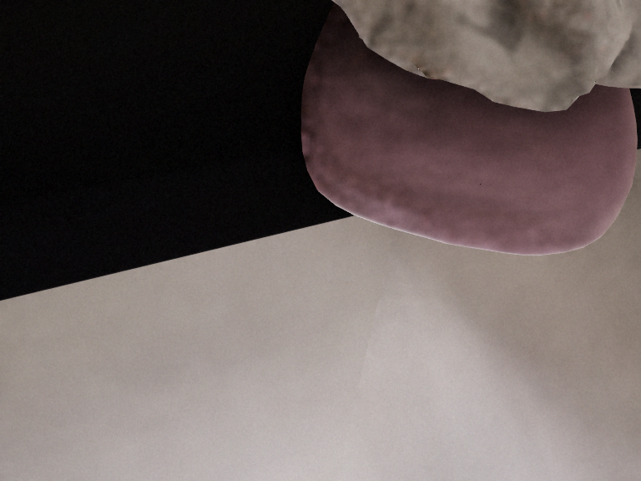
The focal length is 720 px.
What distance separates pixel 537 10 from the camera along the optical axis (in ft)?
0.235

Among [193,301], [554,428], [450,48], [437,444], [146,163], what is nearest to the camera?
[450,48]

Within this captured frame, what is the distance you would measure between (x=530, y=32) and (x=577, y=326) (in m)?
0.132

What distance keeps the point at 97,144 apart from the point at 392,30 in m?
0.042

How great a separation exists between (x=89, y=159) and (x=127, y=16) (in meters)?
0.038

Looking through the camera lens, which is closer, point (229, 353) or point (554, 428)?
point (554, 428)

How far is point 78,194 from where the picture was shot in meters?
0.088

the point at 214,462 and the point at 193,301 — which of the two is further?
the point at 214,462

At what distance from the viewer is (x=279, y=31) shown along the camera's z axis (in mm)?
120

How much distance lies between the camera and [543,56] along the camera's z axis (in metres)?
0.072

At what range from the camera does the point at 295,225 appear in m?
0.109

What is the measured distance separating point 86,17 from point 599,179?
8.3cm

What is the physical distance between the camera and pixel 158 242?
99mm

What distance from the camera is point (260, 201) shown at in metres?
0.102

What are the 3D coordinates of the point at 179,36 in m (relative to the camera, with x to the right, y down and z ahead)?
(-0.023, -0.033, 0.116)

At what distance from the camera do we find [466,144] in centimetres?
8.2

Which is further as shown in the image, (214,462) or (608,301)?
(214,462)

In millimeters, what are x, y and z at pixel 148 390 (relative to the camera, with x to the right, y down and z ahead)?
(-66, 57, 277)

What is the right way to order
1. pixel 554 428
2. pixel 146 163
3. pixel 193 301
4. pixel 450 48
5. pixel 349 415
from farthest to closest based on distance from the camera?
pixel 349 415 > pixel 193 301 > pixel 554 428 > pixel 146 163 > pixel 450 48

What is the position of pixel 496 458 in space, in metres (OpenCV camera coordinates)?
(0.059, 0.073, 0.243)

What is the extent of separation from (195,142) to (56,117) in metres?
0.019

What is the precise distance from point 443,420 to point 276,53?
0.630 ft

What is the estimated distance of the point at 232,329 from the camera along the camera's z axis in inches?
10.74
